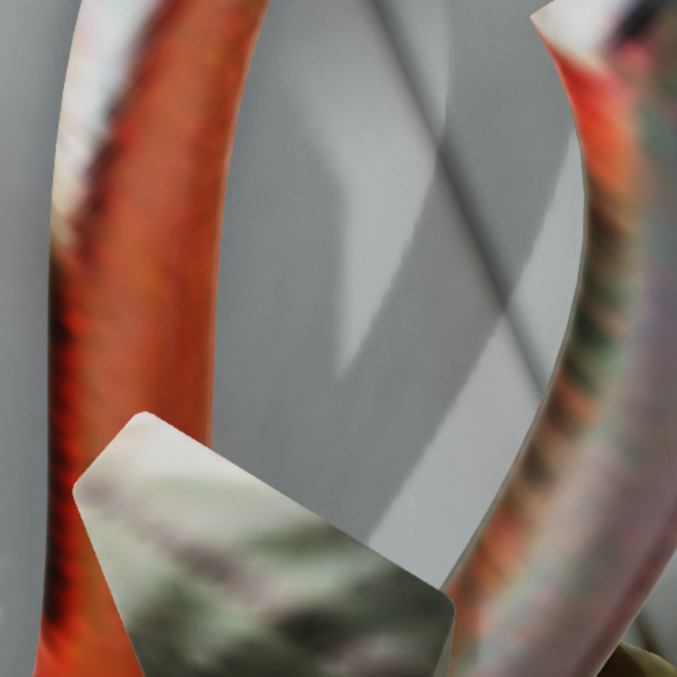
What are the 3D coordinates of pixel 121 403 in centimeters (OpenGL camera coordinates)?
(-2.4, -0.7, -12.5)

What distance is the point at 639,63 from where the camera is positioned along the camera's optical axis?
0.11 metres

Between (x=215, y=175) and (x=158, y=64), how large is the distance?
0.01 metres

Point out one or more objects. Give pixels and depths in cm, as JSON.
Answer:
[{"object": "orange handled pliers", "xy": [658, 305], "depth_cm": 11.8}]

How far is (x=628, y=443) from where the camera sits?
0.397 ft

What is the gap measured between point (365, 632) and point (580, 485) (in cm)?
6.2

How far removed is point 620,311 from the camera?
0.12m

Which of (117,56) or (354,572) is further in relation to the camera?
(117,56)

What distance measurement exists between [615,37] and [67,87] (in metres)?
0.06

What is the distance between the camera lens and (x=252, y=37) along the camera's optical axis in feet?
0.40

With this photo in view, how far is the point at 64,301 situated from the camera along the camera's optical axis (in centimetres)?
12.3

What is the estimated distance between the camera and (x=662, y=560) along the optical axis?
12.4 centimetres

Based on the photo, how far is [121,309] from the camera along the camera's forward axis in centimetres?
12.3

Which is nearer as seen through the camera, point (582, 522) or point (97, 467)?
point (97, 467)

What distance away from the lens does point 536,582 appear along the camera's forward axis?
0.409 ft

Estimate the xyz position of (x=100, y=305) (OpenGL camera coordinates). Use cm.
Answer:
(-2.6, 0.4, -12.3)
